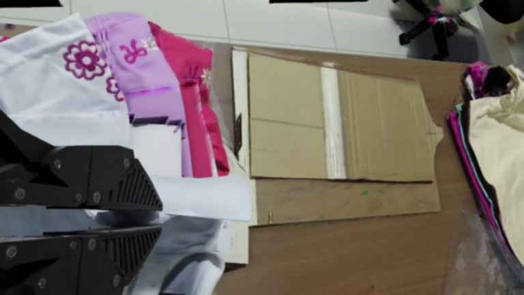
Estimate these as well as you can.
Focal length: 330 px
[request] Is the brown cardboard sheet @ x=345, y=193 further left than the gripper is?
[reply] no
[request] Would moving the gripper 4.9 inches in its pointing direction leave it still before the tan cardboard sheet @ x=310, y=100?
[reply] yes
[request] Which way to the tan cardboard sheet @ x=310, y=100 from the tool tip, left or right?
[reply] right
[request] How far ahead of your fingertips is the brown cardboard sheet @ x=345, y=193, counting only the way the gripper faces, in inches? A rough figure will do. Leave out the unit.
[reply] 13
[request] For the tool to point directly at the brown cardboard sheet @ x=345, y=193, does it move up or down in the camera picture?
[reply] up
